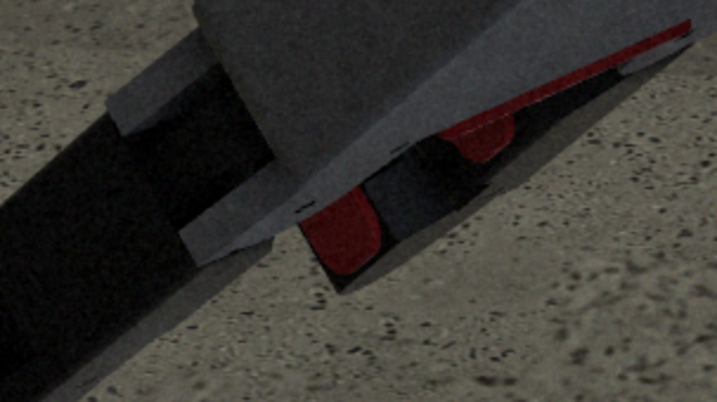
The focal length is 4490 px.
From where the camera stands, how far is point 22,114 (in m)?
1.90

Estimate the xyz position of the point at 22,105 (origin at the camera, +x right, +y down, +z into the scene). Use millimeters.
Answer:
(-143, -41, 1907)

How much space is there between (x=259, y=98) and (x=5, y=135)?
0.97m

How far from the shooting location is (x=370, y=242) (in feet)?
3.68

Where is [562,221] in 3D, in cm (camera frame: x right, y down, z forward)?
(8.2, 0.8, 180.0)

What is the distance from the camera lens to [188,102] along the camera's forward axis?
962 millimetres

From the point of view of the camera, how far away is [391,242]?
1.12 m

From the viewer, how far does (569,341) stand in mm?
1704

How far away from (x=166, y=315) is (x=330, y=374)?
68.5 cm

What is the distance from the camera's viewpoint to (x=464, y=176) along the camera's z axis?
1099 mm

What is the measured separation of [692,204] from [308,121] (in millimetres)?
923

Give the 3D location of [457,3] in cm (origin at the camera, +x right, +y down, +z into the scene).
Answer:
(1.9, -3.8, 85.6)

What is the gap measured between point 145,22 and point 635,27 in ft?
3.41

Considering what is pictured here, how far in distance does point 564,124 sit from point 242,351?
2.123 ft

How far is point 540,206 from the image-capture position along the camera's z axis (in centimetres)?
181.2

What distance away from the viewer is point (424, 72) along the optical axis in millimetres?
871

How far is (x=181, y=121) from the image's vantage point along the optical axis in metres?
0.97
